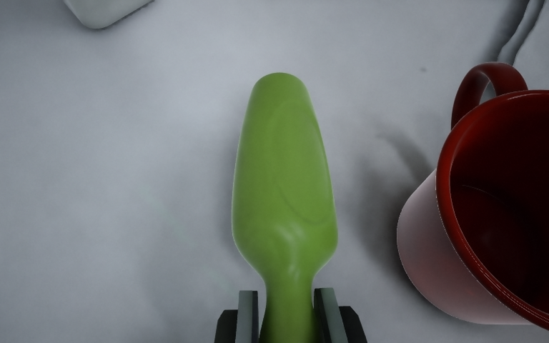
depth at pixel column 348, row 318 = 12.7 centimetres
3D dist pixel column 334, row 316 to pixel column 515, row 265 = 13.7 centimetres
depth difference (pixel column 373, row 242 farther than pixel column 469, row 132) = 6.2 centimetres
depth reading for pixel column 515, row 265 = 20.6 centimetres
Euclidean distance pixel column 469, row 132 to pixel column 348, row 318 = 8.4 centimetres
